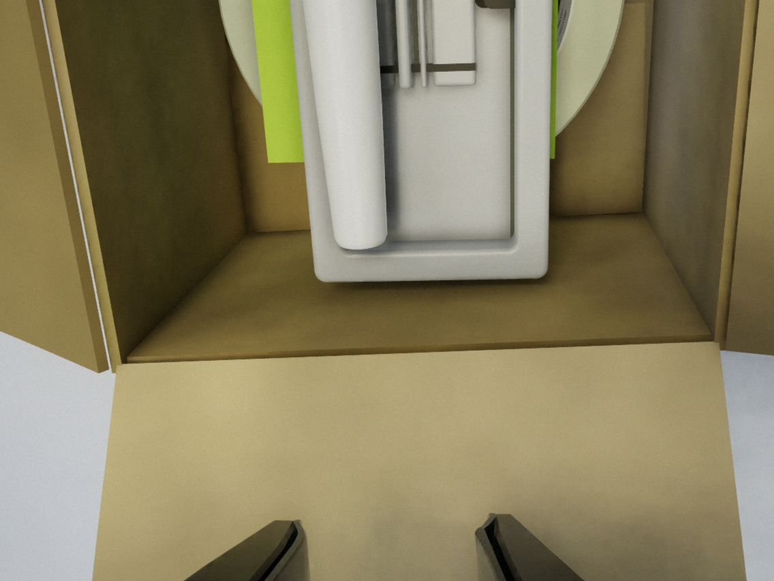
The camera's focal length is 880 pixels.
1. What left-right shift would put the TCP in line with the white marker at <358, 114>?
It's 0.4 in left.
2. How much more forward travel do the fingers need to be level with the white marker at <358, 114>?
3.2 in forward.
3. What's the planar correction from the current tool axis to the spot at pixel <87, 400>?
To center the spot at pixel <87, 400> on the tool axis, the gripper moves 4.9 in left and 2.4 in down.
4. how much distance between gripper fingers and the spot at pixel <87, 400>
The fingertips are 9.1 in from the spot at pixel <87, 400>.
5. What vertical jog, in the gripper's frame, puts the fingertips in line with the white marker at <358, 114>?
Moving 2.2 in up aligns it.
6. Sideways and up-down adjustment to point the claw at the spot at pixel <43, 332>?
Move 3.4 in left and 0.3 in up.
